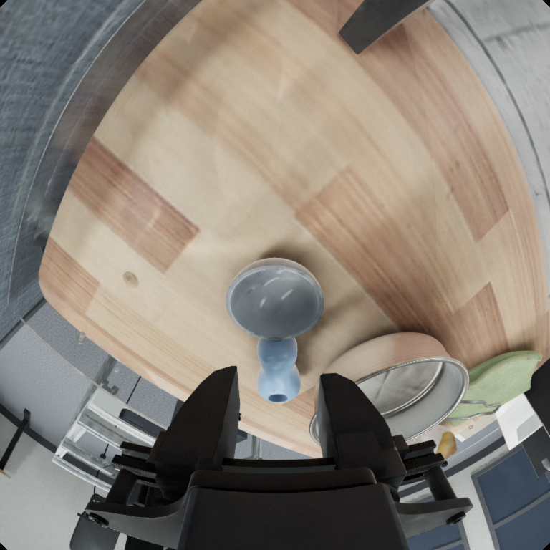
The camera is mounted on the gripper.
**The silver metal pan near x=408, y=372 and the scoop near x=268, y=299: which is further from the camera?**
the silver metal pan

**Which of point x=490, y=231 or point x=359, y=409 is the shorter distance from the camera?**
point x=359, y=409

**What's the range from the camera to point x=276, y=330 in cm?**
11.0cm

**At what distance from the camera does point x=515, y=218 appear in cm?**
9.7cm

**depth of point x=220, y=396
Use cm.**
7.6cm

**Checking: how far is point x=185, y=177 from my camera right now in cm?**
9.3cm

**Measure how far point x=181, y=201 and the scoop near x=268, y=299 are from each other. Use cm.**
5.5cm

